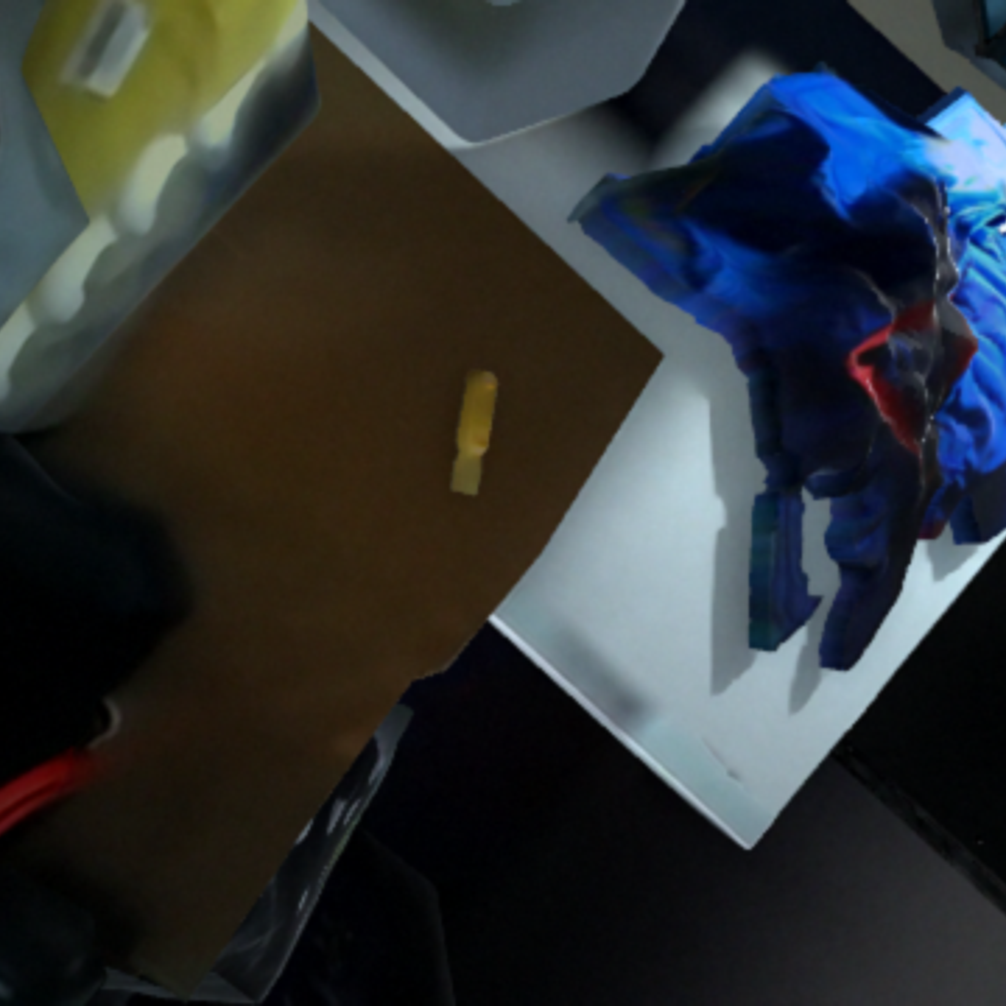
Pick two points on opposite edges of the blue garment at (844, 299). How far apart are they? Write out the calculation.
Physical size ~ 24.4 cm
Endpoints: (744, 106), (972, 544)
Size in pixels = sqrt((972 - 744)**2 + (544 - 106)**2) = 494 px
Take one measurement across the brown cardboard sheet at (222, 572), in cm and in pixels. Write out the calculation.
Physical size ~ 39.6 cm
Endpoints: (14, 866), (492, 192)
Size in pixels = sqrt((492 - 14)**2 + (866 - 192)**2) = 826 px
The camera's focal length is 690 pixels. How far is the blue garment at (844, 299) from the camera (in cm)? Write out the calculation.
Depth = focal length * physical size / size in pixels = 690 * 24.4 / 494 = 34.1 cm
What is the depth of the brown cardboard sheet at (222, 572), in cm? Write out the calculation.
Depth = focal length * physical size / size in pixels = 690 * 39.6 / 826 = 33.1 cm
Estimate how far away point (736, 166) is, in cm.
32.2
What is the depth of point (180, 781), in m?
0.33
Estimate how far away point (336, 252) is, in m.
0.34
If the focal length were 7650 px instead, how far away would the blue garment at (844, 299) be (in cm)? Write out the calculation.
Depth = focal length * physical size / size in pixels = 7650 * 24.4 / 494 = 377.9 cm
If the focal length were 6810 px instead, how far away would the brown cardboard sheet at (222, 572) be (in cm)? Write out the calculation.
Depth = focal length * physical size / size in pixels = 6810 * 39.6 / 826 = 326.5 cm
